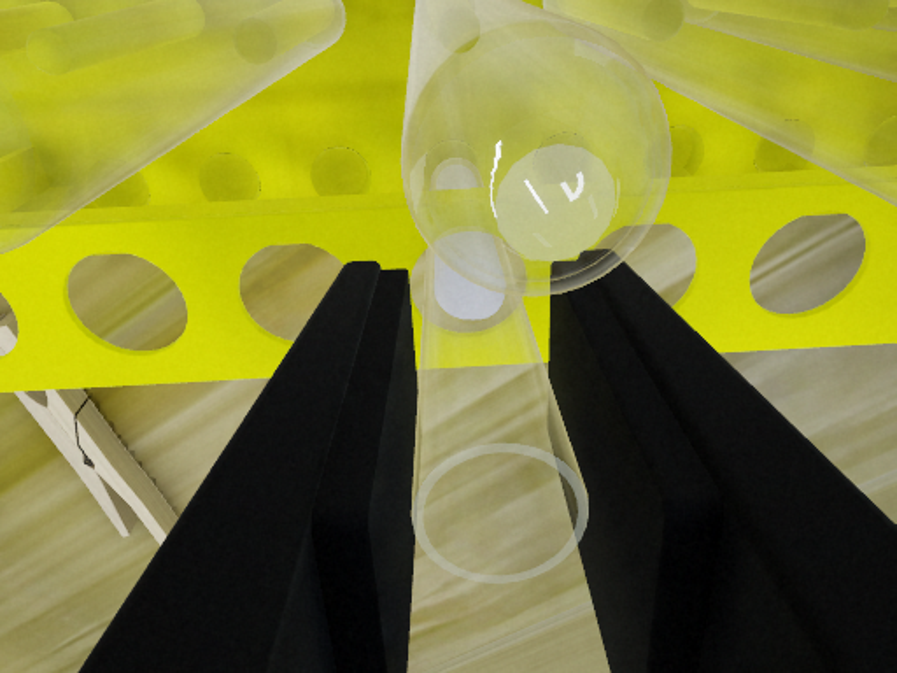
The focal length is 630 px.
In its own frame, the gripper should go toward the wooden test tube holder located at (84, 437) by 136 mm left and 98 mm down.
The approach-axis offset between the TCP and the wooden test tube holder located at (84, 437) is 127 mm.
